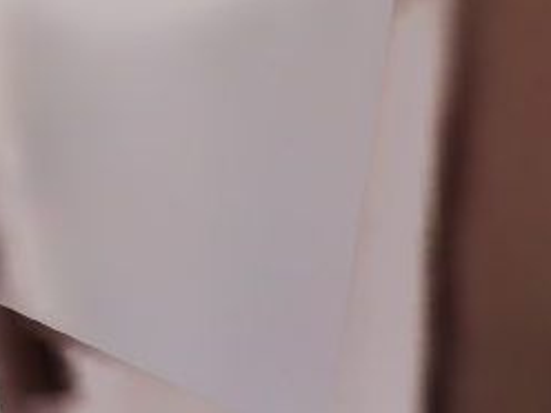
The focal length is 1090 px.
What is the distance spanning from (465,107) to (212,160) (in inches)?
1.22

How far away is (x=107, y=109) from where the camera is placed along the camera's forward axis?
0.306 ft

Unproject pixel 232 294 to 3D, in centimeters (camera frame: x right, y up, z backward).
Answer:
(-0.4, -0.8, -9.9)

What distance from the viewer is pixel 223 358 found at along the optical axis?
10.2 cm

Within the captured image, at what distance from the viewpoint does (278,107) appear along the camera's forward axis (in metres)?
0.09

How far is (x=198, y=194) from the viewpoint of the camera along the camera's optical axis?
3.77 inches

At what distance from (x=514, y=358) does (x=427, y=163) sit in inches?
1.02

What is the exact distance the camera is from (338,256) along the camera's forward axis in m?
0.10

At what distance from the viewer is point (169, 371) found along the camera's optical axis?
10.3 cm

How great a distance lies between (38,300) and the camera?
0.10m

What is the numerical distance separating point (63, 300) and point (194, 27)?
0.093 ft

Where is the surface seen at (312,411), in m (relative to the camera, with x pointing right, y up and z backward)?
(0.004, -0.020, -0.104)

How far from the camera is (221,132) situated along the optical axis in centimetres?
9.4

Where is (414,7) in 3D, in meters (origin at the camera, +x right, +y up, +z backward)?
(0.014, 0.020, -0.108)

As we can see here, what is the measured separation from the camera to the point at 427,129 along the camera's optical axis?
113mm
